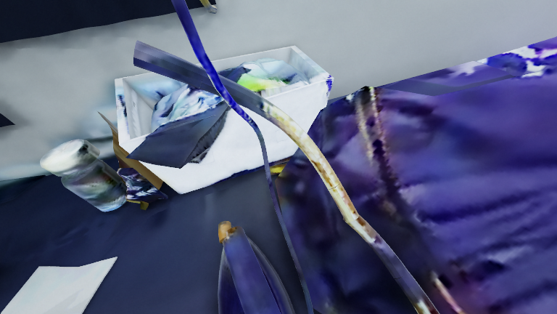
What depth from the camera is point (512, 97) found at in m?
0.315

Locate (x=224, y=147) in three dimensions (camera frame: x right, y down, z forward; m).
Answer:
(-0.123, -0.022, 0.396)

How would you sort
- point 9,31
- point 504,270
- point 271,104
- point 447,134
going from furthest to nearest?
1. point 9,31
2. point 447,134
3. point 504,270
4. point 271,104

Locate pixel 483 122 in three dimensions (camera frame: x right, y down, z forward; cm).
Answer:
(33.8, -5.7, 28.8)

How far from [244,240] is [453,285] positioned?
24.7 centimetres

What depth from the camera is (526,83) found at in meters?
0.332

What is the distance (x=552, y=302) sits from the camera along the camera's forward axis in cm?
16.8

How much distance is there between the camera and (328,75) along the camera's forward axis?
0.405 meters

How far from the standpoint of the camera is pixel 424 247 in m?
0.215

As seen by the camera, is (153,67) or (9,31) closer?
(153,67)

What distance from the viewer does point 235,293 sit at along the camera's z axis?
0.816 ft

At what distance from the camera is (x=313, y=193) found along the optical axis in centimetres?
32.0

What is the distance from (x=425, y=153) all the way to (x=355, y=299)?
0.233 metres

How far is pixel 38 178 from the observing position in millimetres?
529

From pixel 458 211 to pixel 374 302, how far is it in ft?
0.514

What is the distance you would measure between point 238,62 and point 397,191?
0.460 meters

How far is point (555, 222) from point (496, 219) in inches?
2.00

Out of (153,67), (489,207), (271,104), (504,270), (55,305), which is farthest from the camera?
(55,305)

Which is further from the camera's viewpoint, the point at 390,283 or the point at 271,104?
the point at 390,283

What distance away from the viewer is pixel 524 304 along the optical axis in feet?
0.559

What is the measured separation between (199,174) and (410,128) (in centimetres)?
44.5

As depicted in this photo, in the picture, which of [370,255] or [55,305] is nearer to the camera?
[370,255]

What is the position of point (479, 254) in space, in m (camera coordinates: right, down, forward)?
(0.224, 0.108, 0.194)
